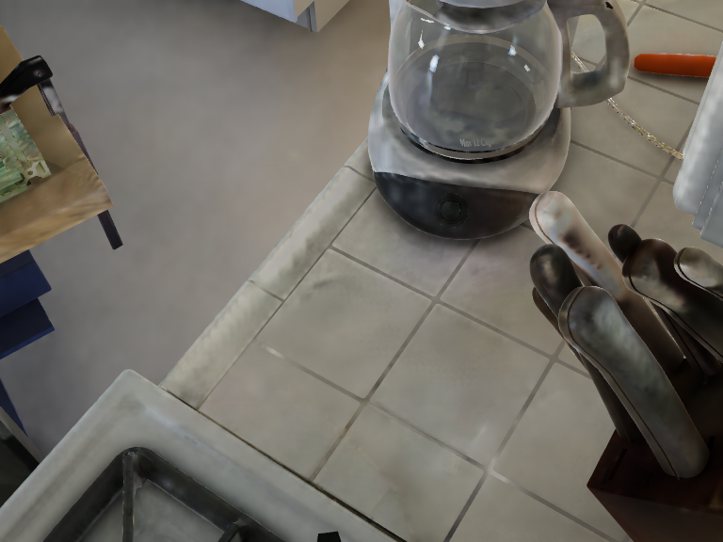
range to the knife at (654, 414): 45.2 centimetres
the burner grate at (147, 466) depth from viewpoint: 69.5 centimetres
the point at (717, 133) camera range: 22.6 centimetres
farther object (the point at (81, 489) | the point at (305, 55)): the point at (305, 55)
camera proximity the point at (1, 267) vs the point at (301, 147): the point at (1, 267)
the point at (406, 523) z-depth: 66.7 centimetres
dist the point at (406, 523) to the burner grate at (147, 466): 20.5 centimetres
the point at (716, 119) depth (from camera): 22.3 centimetres
